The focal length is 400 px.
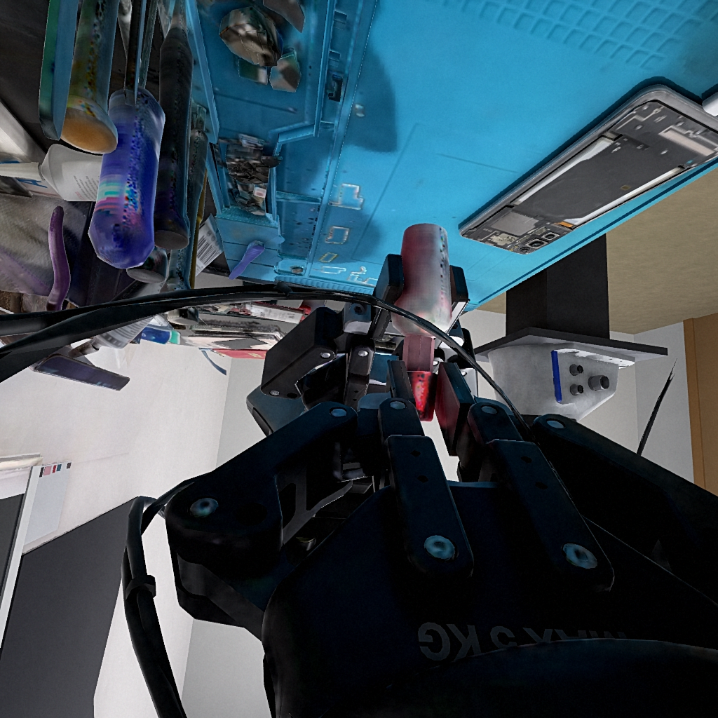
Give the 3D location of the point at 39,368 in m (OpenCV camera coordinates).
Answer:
(-0.240, 0.007, 0.302)

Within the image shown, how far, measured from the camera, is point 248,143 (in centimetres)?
24.8

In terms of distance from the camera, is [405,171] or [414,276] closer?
[414,276]

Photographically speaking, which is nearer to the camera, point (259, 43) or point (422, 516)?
point (422, 516)

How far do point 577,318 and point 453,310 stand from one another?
552mm

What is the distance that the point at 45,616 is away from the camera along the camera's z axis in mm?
559

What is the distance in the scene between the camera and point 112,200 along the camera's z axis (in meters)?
0.109

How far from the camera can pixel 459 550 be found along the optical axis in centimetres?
7.1

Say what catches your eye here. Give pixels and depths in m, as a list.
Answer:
- teal tweezers (58, 65): 0.074 m
- violet screwdriver (142, 124): 0.117 m

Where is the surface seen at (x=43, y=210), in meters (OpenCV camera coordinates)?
(-0.246, -0.116, 0.314)

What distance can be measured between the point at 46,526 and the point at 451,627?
2.177 ft

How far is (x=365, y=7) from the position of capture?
0.539ft

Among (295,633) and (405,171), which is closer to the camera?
(295,633)

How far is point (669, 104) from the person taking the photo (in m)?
0.192

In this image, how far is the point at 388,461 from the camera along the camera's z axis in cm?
9.8

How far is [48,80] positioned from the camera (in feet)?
0.235

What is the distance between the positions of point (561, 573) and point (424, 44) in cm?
20.9

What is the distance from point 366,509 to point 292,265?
378 millimetres
